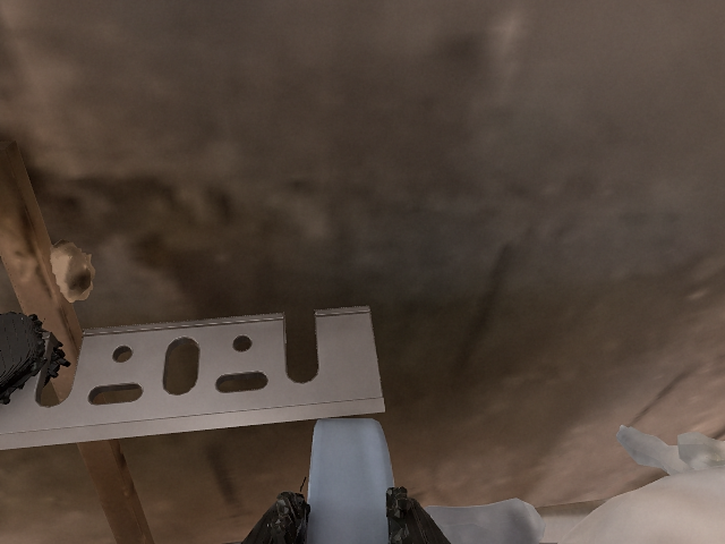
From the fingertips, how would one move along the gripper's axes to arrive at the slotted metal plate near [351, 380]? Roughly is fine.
0 centimeters to the right, 0 centimeters up and 4 centimeters forward.
